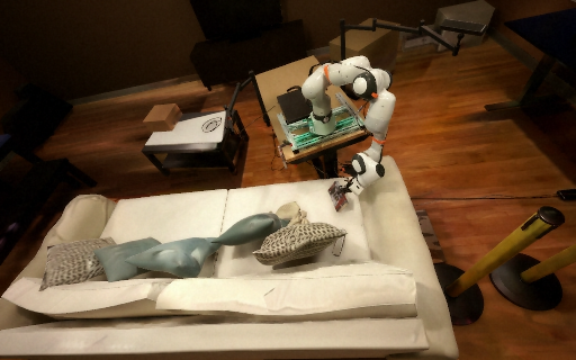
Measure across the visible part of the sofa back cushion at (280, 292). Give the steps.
Real size ≈ 102.4 cm
Endpoints: (157, 300), (416, 285)
Size in the image = √((416 - 157)² + (300 - 285)²) = 259 px
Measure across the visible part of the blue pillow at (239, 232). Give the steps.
Real size ≈ 40.3 cm
Endpoints: (210, 242), (281, 219)
Size in the image = √((281 - 210)² + (242 - 219)²) = 75 px
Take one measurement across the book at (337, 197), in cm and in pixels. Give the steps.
Real size ≈ 17.5 cm
Endpoints: (332, 184), (343, 209)
Size in the image = √((343 - 332)² + (209 - 184)²) = 27 px
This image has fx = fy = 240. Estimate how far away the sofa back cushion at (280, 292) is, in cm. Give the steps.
Distance from the camera = focal length · real size / size in the image = 240 · 102.4 / 259 = 94.9 cm
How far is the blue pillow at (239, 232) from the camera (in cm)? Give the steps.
Distance from the camera = focal length · real size / size in the image = 240 · 40.3 / 75 = 129.0 cm
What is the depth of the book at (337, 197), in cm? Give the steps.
Distance from the camera = focal length · real size / size in the image = 240 · 17.5 / 27 = 155.6 cm
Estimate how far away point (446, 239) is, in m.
1.780
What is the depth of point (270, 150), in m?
2.716
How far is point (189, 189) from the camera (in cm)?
259.1
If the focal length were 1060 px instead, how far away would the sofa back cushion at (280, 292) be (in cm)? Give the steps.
Distance from the camera = focal length · real size / size in the image = 1060 · 102.4 / 259 = 419.1 cm
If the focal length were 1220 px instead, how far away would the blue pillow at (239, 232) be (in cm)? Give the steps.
Distance from the camera = focal length · real size / size in the image = 1220 · 40.3 / 75 = 655.5 cm
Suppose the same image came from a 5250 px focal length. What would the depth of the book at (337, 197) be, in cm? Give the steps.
Distance from the camera = focal length · real size / size in the image = 5250 · 17.5 / 27 = 3402.8 cm
